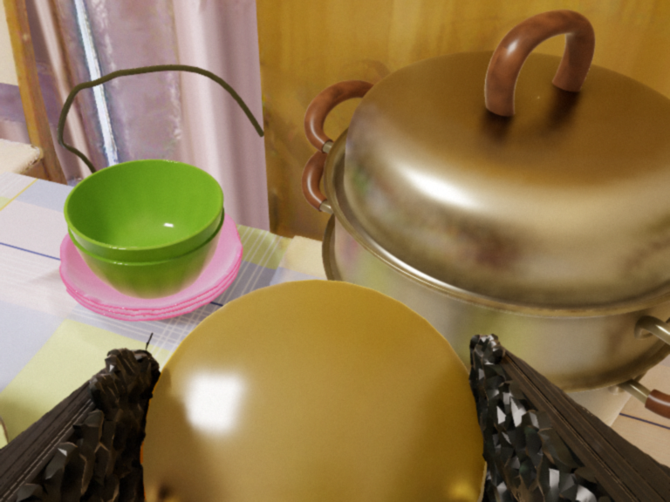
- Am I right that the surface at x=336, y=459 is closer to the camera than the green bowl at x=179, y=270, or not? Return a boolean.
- True
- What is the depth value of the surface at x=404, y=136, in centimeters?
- 40.1 centimeters.
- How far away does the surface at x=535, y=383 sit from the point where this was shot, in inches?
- 3.1 inches.
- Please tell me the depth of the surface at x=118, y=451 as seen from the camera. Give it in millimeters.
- 80 millimeters.
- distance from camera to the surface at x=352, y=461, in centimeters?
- 8.7 centimeters.
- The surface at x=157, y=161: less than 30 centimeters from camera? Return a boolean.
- False
